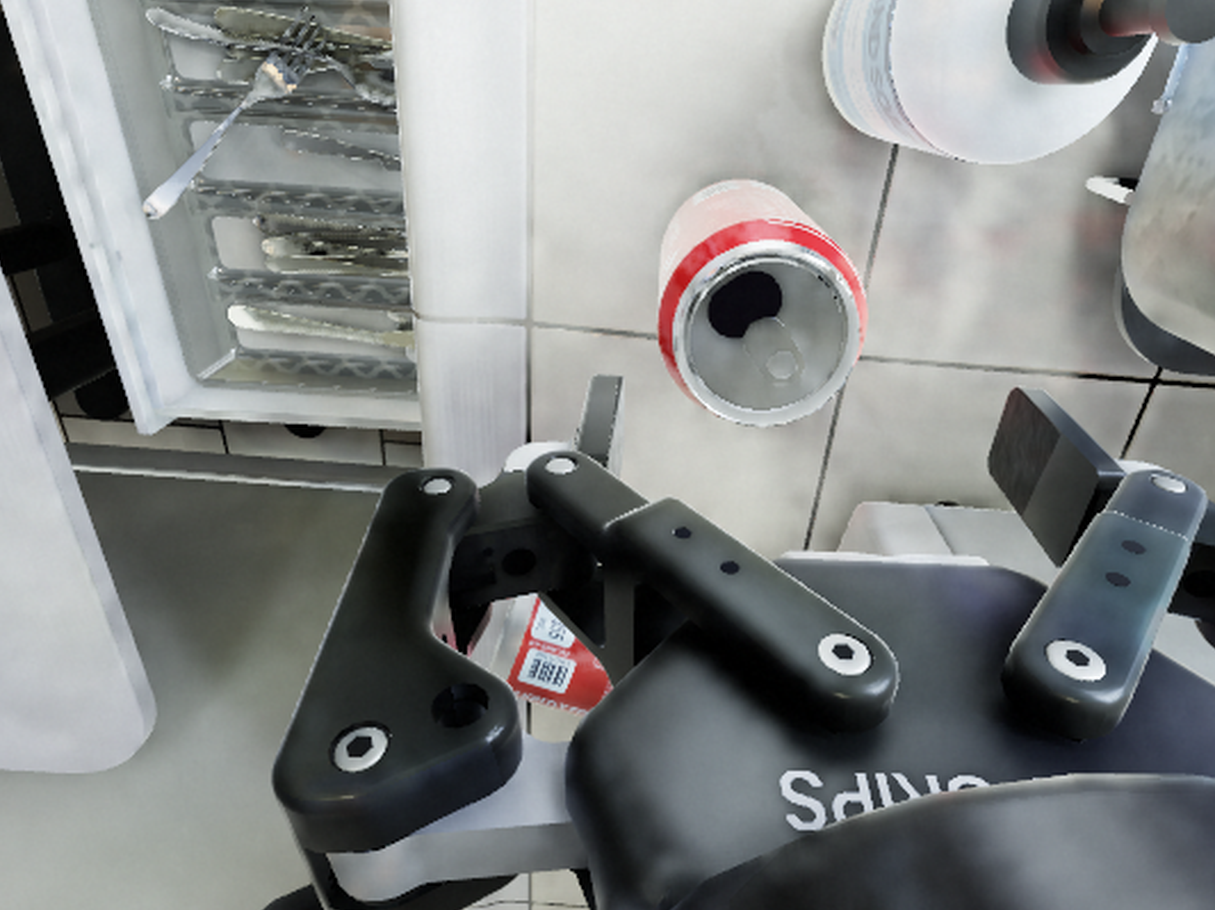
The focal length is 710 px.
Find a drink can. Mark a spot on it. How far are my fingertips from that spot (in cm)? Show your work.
Where the fingertips would meet: pixel (804, 389), depth ≈ 17.2 cm
Drink can: pixel (778, 320), depth ≈ 21.1 cm
Ahead = object depth − fingertip depth = 21.1 − 17.2 = 3.9 cm
Right of the fingertips ≈ 0.0 cm
Down from the fingertips ≈ -2.5 cm
Distance = √(ahead² + right² + down²) = √(3.9² + 0.0² + (-2.5)²) = 4.6 cm
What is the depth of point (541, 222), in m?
0.312
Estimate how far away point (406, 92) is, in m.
0.284
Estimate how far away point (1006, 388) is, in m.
0.349
